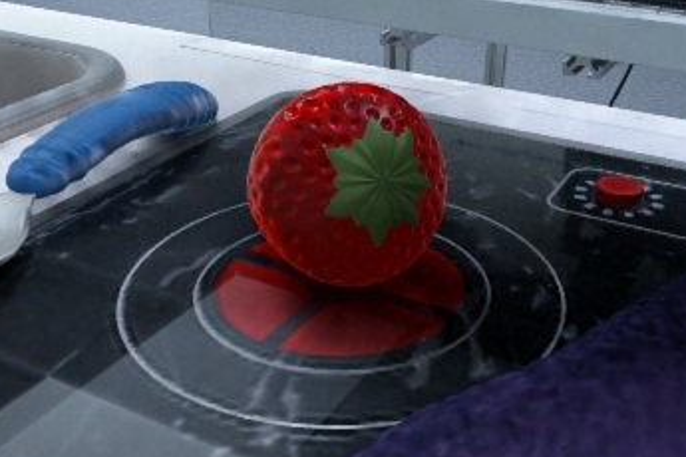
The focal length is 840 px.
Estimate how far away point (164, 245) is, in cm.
18.9
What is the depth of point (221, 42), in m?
0.34
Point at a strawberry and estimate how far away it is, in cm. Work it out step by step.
Location: (335, 215)
Edges: (278, 112), (420, 254)
Size in the image = sqrt((420 - 278)**2 + (254 - 112)**2) = 201 px
Real size ~ 3.8 cm
Distance from the camera = focal length * real size / size in the image = 840 * 3.8 / 201 = 15.9 cm
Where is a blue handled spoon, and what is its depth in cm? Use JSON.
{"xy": [2, 233], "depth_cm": 18.6}
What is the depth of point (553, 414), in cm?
11.7
